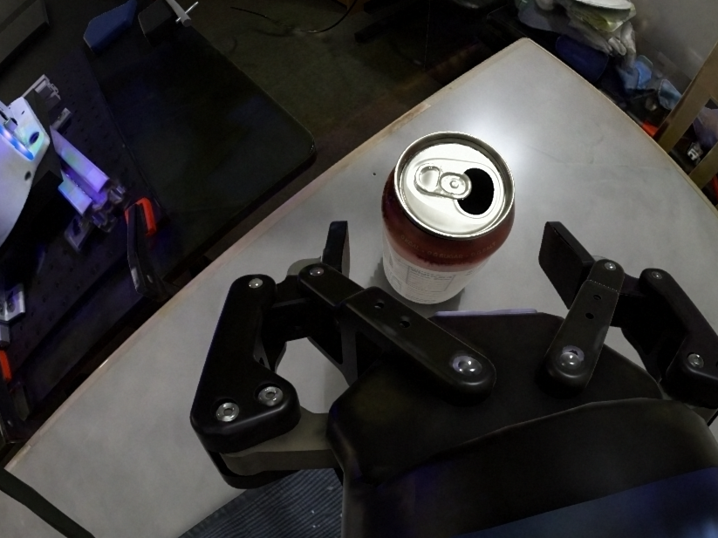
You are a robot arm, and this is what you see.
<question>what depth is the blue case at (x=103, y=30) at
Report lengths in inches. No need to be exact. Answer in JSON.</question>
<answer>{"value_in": 16}</answer>
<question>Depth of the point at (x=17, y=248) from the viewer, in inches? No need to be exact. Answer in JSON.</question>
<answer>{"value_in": 13}</answer>
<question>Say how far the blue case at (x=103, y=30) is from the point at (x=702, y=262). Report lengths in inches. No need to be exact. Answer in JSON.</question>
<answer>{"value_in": 33}</answer>
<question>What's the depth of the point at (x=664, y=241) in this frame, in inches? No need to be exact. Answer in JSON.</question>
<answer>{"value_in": 10}</answer>
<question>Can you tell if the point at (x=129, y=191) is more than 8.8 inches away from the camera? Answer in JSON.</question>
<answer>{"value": true}</answer>
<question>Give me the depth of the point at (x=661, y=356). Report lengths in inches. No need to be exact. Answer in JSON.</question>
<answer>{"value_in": 4}</answer>
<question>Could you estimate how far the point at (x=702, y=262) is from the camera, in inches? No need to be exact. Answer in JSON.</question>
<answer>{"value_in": 10}</answer>
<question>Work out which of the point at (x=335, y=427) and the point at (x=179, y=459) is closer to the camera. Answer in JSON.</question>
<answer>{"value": "point at (x=335, y=427)"}</answer>
